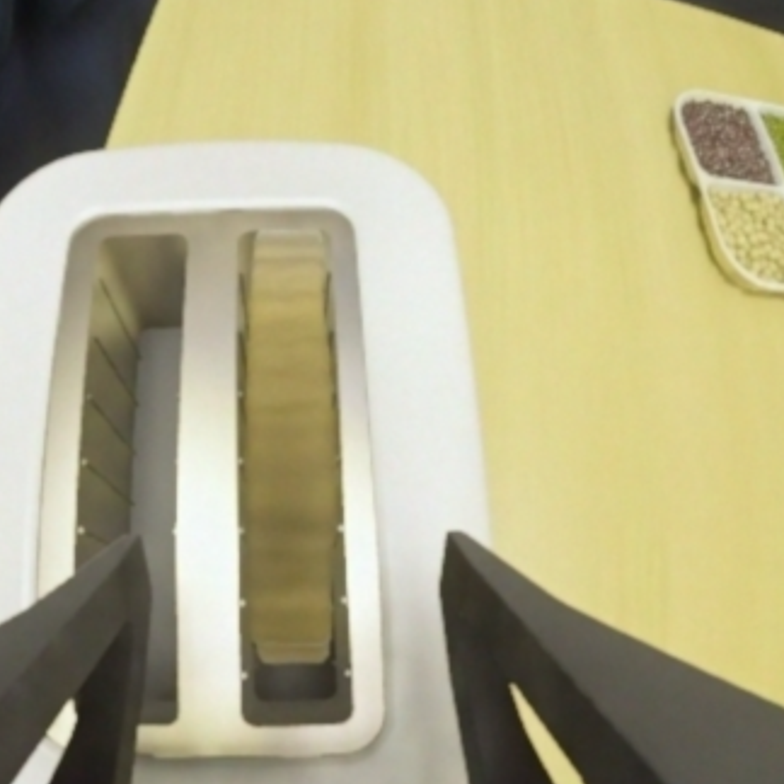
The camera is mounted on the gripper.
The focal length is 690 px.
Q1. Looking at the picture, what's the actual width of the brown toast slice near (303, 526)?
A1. 0.014 m

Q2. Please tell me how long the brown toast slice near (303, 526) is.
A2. 0.087 m

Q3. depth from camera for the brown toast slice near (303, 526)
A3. 0.108 m

